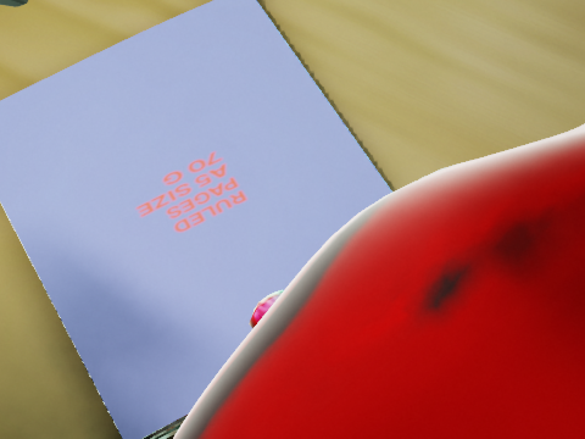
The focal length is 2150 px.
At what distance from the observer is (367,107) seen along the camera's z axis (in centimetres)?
95.0

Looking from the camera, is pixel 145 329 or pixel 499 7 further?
pixel 499 7

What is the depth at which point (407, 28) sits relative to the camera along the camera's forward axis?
0.976m

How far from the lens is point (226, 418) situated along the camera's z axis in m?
0.550

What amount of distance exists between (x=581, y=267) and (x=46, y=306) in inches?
17.54

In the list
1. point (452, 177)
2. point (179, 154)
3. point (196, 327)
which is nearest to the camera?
point (452, 177)

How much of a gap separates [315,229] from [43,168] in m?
0.135

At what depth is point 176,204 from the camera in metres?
0.927

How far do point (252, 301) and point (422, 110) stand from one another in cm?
12.4

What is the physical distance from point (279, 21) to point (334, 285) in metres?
0.461

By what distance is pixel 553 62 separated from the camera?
3.093 ft

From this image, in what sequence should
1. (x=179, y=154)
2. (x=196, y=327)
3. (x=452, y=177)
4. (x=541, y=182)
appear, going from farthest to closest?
1. (x=179, y=154)
2. (x=196, y=327)
3. (x=452, y=177)
4. (x=541, y=182)

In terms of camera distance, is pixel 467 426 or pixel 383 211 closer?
pixel 467 426

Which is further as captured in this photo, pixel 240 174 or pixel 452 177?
pixel 240 174

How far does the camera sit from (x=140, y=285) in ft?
2.960

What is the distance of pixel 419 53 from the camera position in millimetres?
964

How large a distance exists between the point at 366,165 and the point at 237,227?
6.2 centimetres

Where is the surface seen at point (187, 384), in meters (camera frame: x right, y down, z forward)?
(-0.042, 0.066, 0.865)

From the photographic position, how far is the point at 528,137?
0.919m

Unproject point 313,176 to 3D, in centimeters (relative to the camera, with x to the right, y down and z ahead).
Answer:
(0.9, -1.9, 92.2)

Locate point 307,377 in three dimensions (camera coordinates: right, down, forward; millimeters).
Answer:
(4, 40, 541)

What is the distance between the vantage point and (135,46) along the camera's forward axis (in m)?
0.994

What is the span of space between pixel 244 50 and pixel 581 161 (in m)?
0.472
